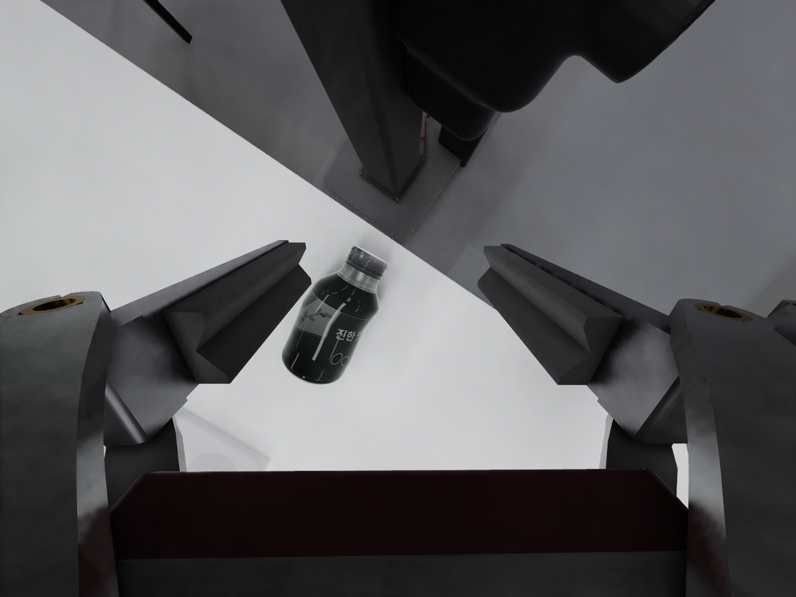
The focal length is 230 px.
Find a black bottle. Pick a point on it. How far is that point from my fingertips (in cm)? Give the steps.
Where the fingertips would meet: at (395, 254), depth: about 11.9 cm
Black bottle: at (326, 353), depth: about 20.7 cm
Ahead = object depth - fingertip depth = 20.7 - 11.9 = 8.8 cm
Right of the fingertips: about -6.2 cm
Down from the fingertips: about 7.0 cm
Total distance = sqrt(ahead^2 + right^2 + down^2) = sqrt(8.8^2 + (-6.2)^2 + 7.0^2) = 12.8 cm
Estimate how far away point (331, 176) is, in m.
0.96
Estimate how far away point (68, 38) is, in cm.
23.6
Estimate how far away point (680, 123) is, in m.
0.91
